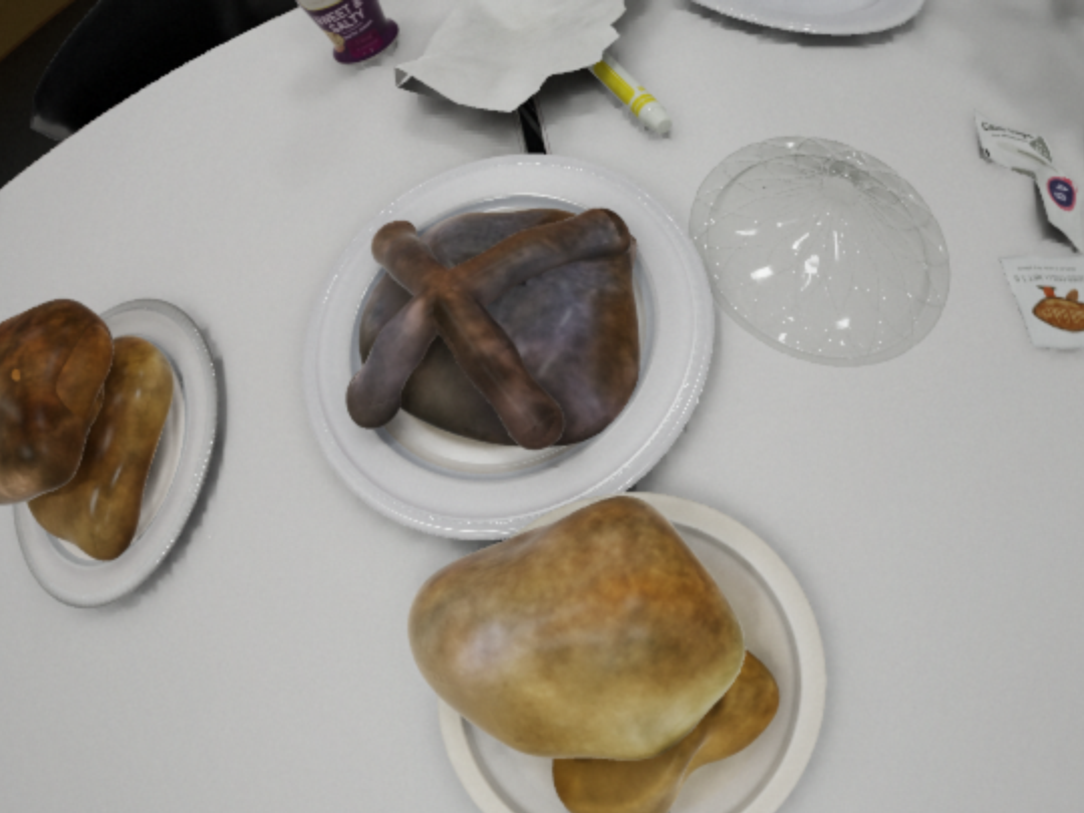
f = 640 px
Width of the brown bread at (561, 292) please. 0.121 m
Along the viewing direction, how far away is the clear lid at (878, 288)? 0.217 m
